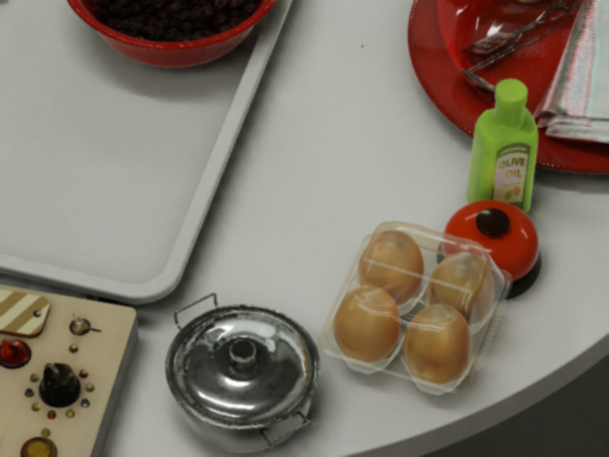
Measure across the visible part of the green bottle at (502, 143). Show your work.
Actual size: about 4.3 cm
Opposite edges: (474, 139), (537, 148)
Size in pixels = sqrt((537 - 474)^2 + (148 - 139)^2) = 64 px
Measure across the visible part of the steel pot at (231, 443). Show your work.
Actual size: about 10.1 cm
Opposite edges: (234, 452), (248, 304)
Size in pixels = sqrt((248 - 234)^2 + (452 - 304)^2) = 149 px
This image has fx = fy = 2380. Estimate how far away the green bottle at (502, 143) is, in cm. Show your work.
Depth = focal length * actual size / size in pixels = 2380 * 4.3 / 64 = 159.9 cm
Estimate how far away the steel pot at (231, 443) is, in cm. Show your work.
Depth = focal length * actual size / size in pixels = 2380 * 10.1 / 149 = 161.3 cm
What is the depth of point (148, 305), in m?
1.611
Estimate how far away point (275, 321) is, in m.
1.553
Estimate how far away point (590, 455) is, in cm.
242.5
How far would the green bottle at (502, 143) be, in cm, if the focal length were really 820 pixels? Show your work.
Depth = focal length * actual size / size in pixels = 820 * 4.3 / 64 = 55.1 cm
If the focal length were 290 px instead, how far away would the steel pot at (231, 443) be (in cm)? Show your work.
Depth = focal length * actual size / size in pixels = 290 * 10.1 / 149 = 19.7 cm
